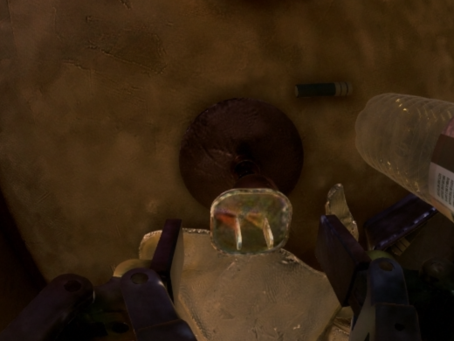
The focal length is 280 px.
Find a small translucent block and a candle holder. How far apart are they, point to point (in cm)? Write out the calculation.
Small translucent block: pixel (248, 222), depth: about 12.0 cm
Candle holder: pixel (271, 155), depth: about 19.3 cm
Gap in the image plane: about 3.6 cm
Depth gap = 19.3 - 12.0 = 7.3 cm
Total distance = sqrt(gap in the image plane^2 + depth gap^2) = sqrt(3.6^2 + 7.3^2) = 8.1 cm
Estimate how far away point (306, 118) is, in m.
0.20
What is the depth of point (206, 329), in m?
0.20
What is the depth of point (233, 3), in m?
0.18
